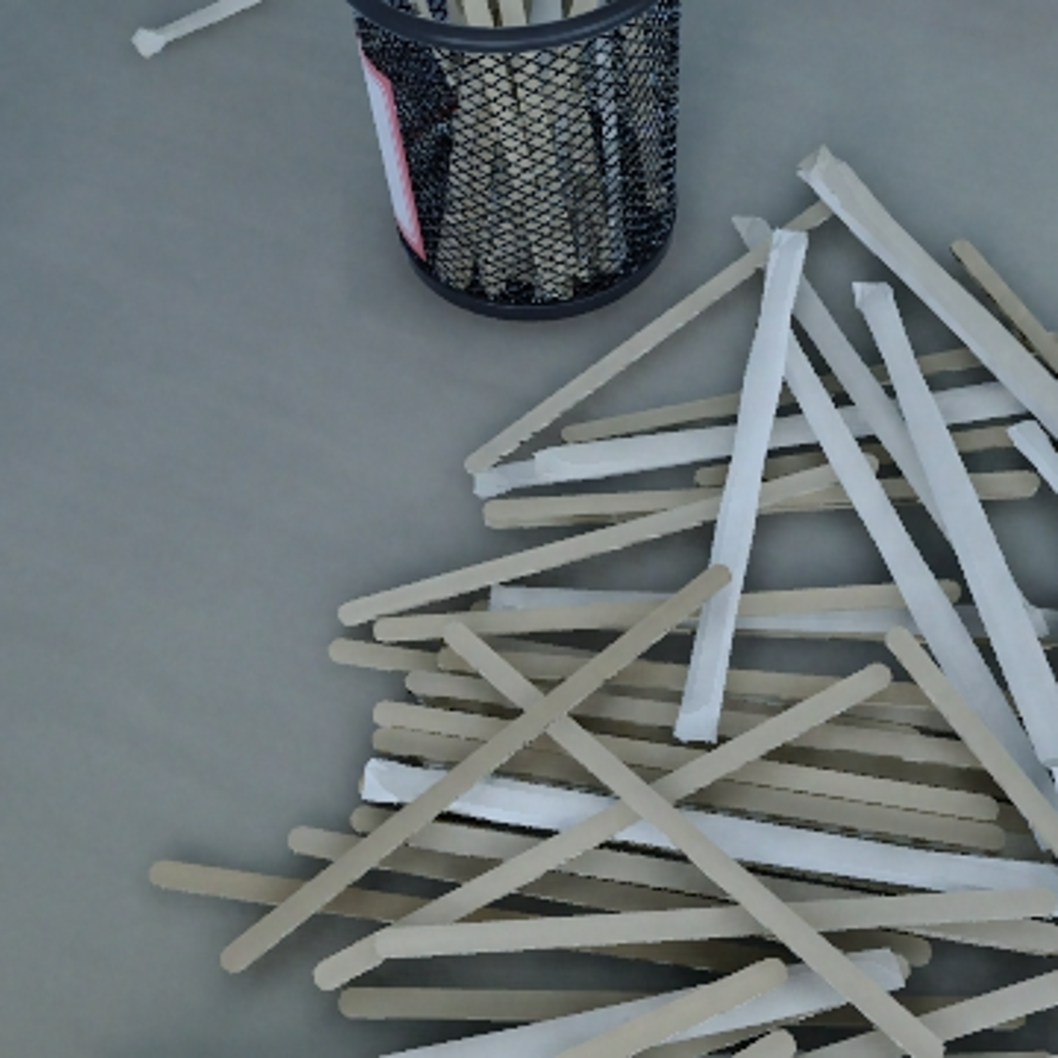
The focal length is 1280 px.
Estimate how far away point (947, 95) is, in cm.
40.3
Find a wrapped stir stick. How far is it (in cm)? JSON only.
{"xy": [836, 204], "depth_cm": 36.5}
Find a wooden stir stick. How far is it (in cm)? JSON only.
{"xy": [489, 448], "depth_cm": 33.4}
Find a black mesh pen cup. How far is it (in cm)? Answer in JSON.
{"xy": [407, 33], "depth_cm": 28.2}
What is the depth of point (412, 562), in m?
0.322
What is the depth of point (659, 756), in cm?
28.5
